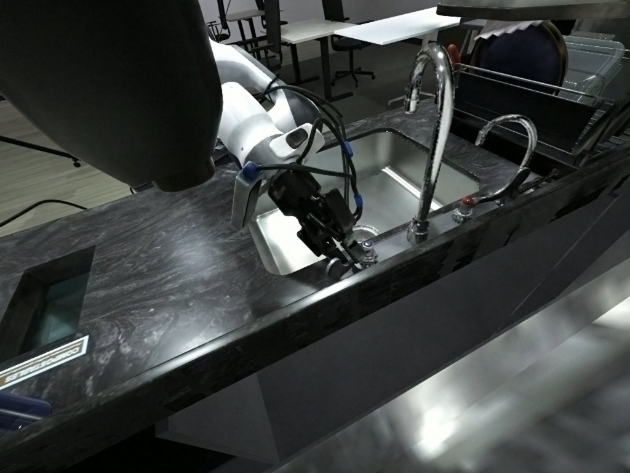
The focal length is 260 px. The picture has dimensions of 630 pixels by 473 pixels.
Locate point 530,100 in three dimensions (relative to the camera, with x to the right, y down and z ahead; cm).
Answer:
(45.0, -28.5, 54.3)

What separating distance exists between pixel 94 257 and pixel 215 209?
10.72 inches

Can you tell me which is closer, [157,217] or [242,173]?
[242,173]

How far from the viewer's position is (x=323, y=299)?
0.318m

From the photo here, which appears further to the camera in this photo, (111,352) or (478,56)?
(478,56)

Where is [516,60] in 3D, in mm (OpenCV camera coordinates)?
(444, -387, 572)

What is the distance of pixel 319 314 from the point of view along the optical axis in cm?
37.0

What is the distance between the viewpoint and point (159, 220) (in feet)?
2.079

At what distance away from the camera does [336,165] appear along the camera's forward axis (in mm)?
852

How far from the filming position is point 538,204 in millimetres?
408

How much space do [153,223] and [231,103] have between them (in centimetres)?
39.5

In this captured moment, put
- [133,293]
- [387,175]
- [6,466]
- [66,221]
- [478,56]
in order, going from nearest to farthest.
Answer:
[6,466] < [133,293] < [478,56] < [66,221] < [387,175]

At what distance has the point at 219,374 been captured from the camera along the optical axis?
360 mm

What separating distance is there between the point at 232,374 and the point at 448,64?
0.478m

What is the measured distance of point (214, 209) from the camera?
637 mm

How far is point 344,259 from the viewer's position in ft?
1.399

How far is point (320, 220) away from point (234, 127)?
18.9cm
